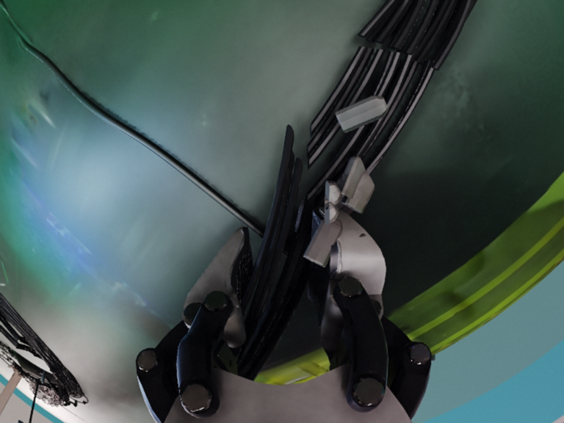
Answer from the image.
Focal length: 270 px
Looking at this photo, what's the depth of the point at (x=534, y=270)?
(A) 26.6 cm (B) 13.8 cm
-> (B)
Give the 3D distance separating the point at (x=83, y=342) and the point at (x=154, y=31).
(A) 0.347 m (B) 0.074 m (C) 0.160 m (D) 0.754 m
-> (A)
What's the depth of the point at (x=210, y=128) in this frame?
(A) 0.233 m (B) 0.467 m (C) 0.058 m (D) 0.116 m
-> (D)
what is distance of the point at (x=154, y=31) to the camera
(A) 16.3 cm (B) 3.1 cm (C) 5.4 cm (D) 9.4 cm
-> (D)
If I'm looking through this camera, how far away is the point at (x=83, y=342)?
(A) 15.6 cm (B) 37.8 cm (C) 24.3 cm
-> (C)
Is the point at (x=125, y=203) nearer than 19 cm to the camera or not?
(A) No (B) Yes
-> (B)
